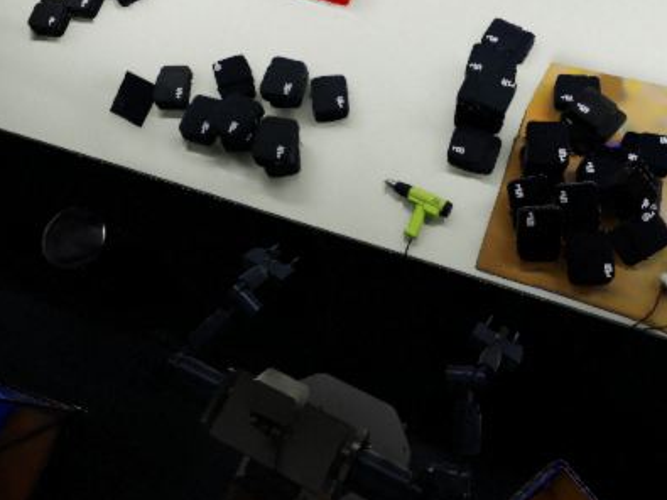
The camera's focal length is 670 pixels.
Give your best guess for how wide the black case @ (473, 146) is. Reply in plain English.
I'd say 0.18 m.
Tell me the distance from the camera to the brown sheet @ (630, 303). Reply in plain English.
Close to 2.19 m.
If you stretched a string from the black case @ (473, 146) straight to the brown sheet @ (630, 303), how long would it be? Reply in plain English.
Around 0.74 m, point to point.
